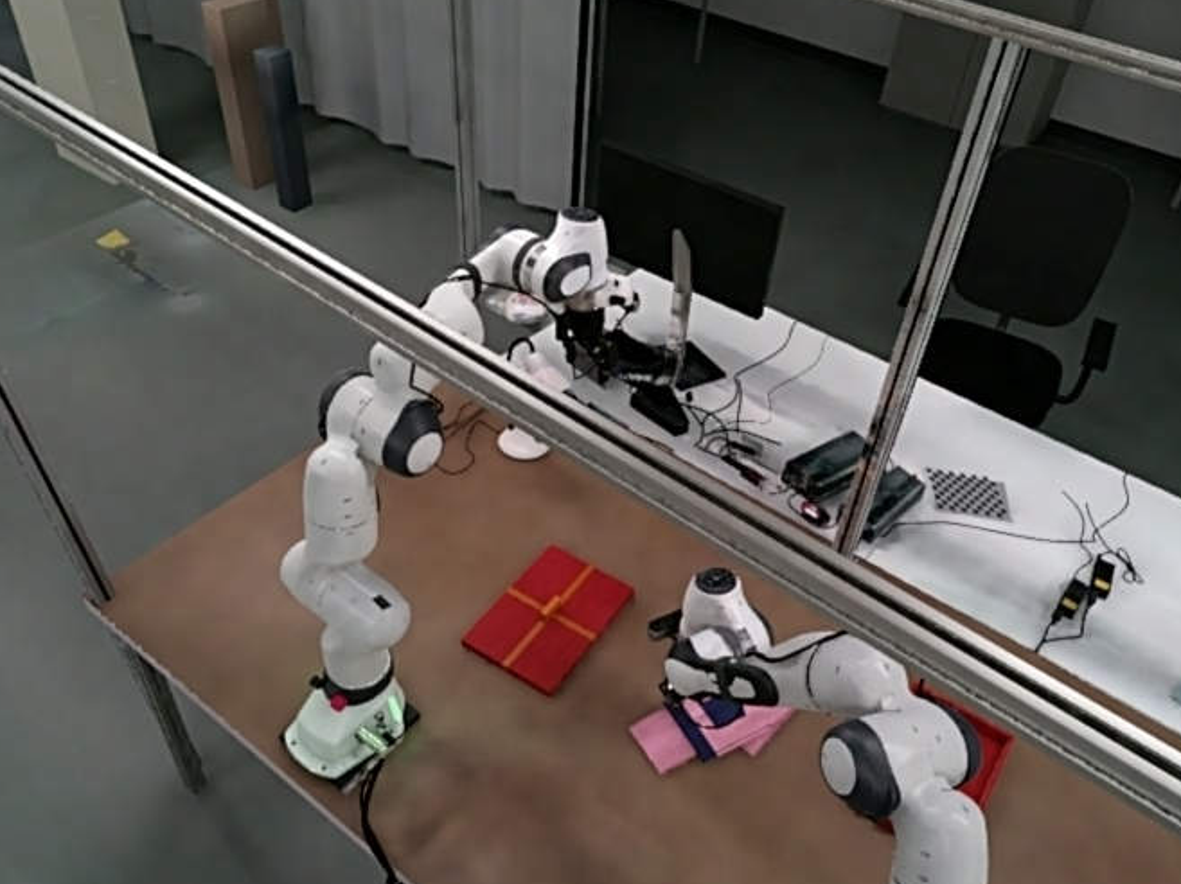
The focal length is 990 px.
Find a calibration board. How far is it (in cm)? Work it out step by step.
Position in the image: (987, 498)
Opposite edges: (933, 489), (1008, 501)
Apparent size = √((1008 - 933)² + (501 - 489)²) = 76 px
Physical size ≈ 18.7 cm
Depth = focal length · physical size / apparent size = 990 · 18.7 / 76 = 243.6 cm
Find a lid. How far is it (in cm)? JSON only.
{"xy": [577, 602], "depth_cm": 211.8}
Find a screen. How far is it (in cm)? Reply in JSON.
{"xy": [710, 220], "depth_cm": 241.3}
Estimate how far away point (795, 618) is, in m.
2.16
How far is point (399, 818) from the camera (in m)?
1.75
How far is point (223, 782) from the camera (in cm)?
253.5
